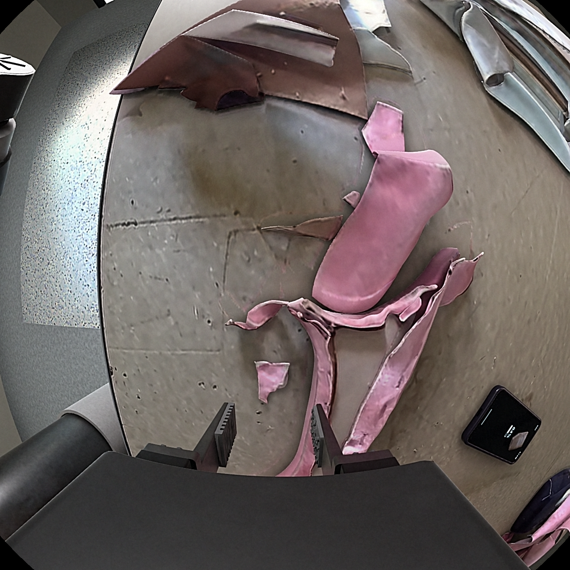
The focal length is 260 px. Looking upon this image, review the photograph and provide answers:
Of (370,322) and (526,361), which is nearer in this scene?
(370,322)

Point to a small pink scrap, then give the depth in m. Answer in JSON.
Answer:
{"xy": [273, 371], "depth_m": 0.226}

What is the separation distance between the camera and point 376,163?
0.202 metres

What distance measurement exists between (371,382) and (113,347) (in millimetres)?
253

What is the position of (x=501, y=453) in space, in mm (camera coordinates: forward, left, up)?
(220, -301, -235)

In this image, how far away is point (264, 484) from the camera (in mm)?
71

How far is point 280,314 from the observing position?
22.6cm

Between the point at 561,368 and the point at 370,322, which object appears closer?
the point at 370,322

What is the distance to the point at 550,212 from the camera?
0.222m

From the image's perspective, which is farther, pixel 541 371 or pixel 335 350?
pixel 541 371

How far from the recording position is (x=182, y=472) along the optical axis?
73 mm

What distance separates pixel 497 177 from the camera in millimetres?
222

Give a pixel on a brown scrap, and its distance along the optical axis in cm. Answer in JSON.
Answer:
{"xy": [310, 229], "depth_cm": 22.1}

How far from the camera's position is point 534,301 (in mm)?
226

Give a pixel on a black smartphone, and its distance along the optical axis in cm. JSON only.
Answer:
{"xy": [507, 412], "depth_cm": 21.9}

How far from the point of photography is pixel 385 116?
0.704ft

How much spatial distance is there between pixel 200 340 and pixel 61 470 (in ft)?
1.182

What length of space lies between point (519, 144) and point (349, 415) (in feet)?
1.343

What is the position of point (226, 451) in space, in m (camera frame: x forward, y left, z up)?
(0.124, 0.033, -0.094)

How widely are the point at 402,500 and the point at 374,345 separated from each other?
149mm
